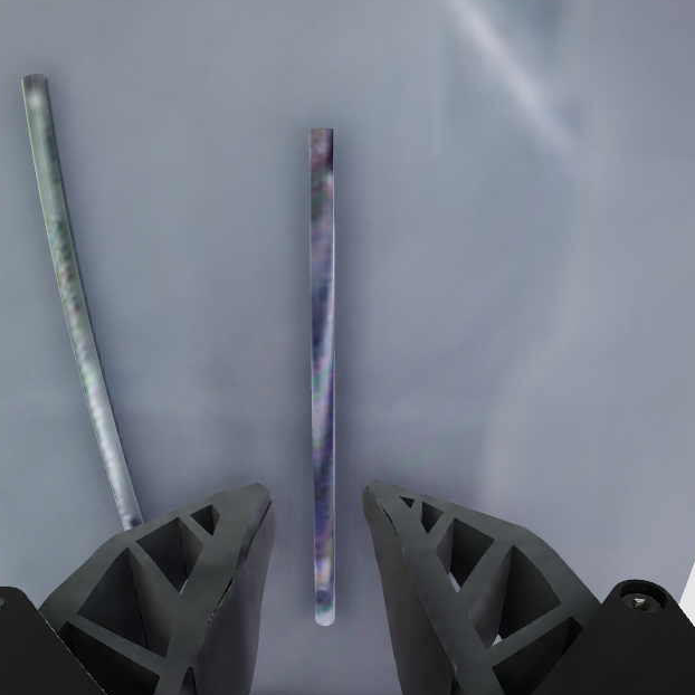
(1) Looking at this photo, what's the depth of the spot at 382,570?
Solution: About 4.0 inches.
(2) Distance of the spot at 210,505 from the lens?
Solution: About 4.2 inches.
(3) What's the z-distance of the rod at 326,529 from the camera?
Solution: About 5.4 inches.
(4) How far back from the lens is the spot at 316,598?
Solution: About 5.6 inches.
(5) Tell me by how much the spot at 324,230 is farther from the camera than the spot at 631,684.
Solution: About 2.8 inches.
(6) The spot at 227,573 — depth?
Solution: About 3.0 inches.
